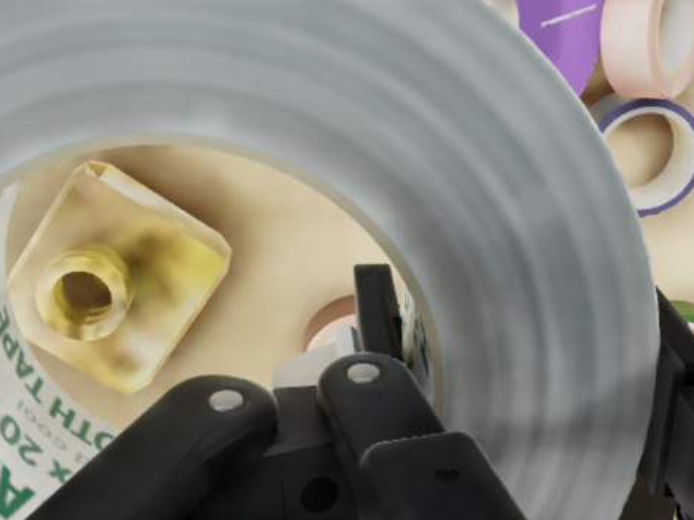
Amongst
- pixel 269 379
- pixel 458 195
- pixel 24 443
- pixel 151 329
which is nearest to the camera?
pixel 458 195

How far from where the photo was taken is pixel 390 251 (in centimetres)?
12.9

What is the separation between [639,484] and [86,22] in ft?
0.73

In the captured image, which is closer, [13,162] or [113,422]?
[13,162]

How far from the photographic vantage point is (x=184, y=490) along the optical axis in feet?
0.34

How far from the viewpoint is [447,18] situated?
11.9cm

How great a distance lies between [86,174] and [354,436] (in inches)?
6.59

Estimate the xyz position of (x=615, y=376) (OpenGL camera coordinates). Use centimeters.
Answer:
(3.8, -1.6, -13.7)

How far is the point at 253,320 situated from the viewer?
29.0cm

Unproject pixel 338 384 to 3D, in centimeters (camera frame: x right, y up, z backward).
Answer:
(-0.1, -1.5, -12.0)

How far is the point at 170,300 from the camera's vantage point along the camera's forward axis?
0.27 meters

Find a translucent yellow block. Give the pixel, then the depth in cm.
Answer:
(132,268), 26.2 cm

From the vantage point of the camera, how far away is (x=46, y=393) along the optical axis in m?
0.18

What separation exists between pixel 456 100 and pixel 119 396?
203 mm

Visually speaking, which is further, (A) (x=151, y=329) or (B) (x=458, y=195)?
(A) (x=151, y=329)

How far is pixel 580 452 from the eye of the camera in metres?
0.14

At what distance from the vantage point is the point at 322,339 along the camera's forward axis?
0.28 metres

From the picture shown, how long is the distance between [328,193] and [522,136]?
1.02 inches
